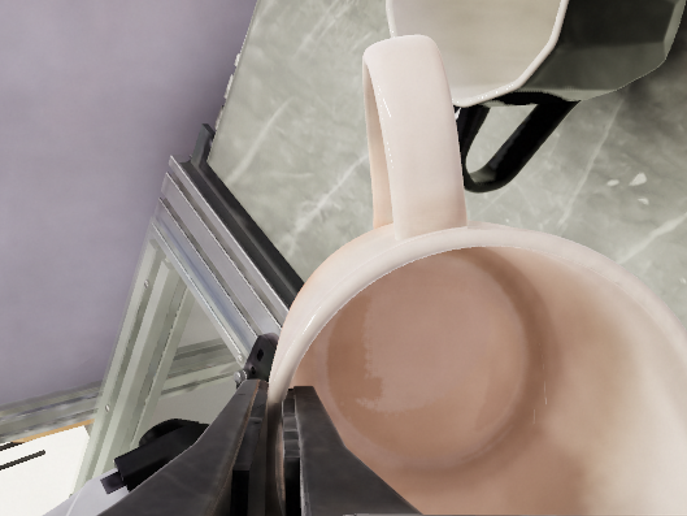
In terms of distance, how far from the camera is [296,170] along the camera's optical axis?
1.763ft

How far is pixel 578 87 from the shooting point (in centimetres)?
28.9

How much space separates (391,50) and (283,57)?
15.83 inches

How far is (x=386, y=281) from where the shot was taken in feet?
0.717

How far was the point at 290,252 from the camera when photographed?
0.555 meters

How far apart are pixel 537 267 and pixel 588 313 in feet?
0.060

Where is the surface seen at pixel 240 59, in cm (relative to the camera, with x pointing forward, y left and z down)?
(57.1, 7.9, -15.4)

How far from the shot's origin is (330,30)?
0.492 meters

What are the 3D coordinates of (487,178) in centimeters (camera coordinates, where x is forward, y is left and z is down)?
(31.8, -6.2, -3.4)

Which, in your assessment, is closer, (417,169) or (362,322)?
(417,169)

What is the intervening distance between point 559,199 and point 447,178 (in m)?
0.256

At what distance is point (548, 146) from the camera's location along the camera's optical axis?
1.258ft

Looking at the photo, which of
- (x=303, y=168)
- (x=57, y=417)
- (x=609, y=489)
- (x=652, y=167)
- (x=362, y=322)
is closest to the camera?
(x=609, y=489)

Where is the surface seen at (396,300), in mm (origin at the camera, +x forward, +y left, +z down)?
(219, -16, 13)

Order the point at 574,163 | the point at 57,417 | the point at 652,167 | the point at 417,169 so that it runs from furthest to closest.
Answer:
the point at 57,417, the point at 574,163, the point at 652,167, the point at 417,169

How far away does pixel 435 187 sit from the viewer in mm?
144

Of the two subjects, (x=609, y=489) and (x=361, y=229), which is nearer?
(x=609, y=489)

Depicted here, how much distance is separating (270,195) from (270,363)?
127mm

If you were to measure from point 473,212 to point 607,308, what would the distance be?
26.0cm

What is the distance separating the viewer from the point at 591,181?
1.208 ft

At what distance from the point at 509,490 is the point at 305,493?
130mm

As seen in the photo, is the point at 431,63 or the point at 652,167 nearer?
the point at 431,63

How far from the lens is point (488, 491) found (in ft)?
0.695
